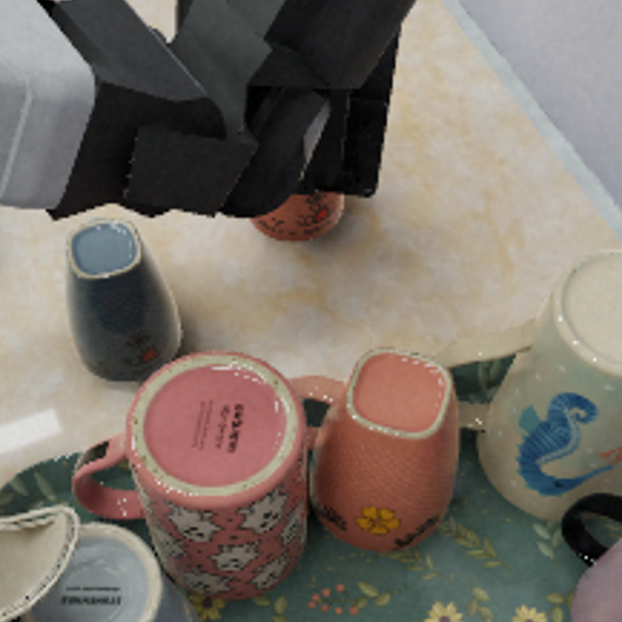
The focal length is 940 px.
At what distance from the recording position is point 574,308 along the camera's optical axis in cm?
45.6

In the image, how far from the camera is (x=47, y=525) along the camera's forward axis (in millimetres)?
368

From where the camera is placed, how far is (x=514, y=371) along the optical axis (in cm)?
50.4

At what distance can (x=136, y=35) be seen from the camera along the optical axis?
36.6 cm

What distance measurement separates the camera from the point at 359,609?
50.0 cm

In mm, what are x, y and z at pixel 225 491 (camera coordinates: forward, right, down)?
(413, -39, 81)

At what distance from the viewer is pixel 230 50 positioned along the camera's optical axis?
38.0 centimetres

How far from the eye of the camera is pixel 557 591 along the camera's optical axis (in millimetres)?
511

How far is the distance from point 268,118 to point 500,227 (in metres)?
0.318

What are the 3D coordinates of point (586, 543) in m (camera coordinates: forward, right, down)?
(0.514, 0.153, 0.129)

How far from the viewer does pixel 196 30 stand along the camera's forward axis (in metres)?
0.391

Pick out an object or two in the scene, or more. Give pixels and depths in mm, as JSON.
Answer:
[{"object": "large pink patterned mug", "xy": [202, 462], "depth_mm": 425}, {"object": "small blue grey cup", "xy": [113, 313], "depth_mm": 545}, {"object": "tall cream mug", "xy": [589, 396], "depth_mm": 450}]
